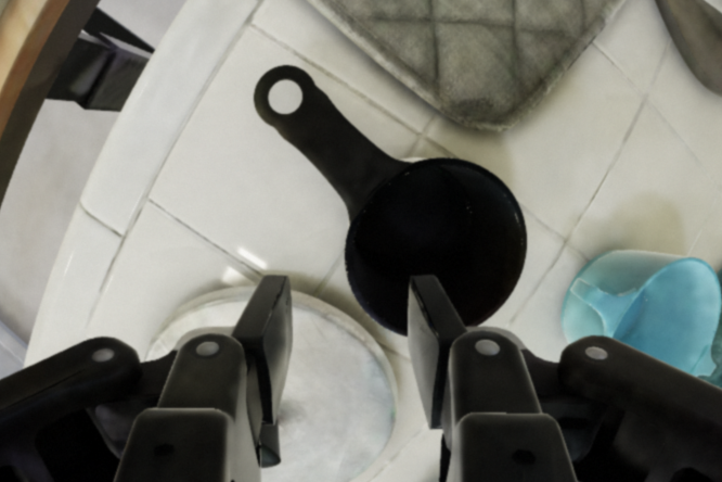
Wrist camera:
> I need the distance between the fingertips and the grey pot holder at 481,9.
17.1 cm.
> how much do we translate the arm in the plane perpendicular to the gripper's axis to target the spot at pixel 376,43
1.4 cm to the right and 9.0 cm up.
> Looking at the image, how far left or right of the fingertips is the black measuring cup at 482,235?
6.9 cm to the right.
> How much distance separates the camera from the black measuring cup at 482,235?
20.5 cm.
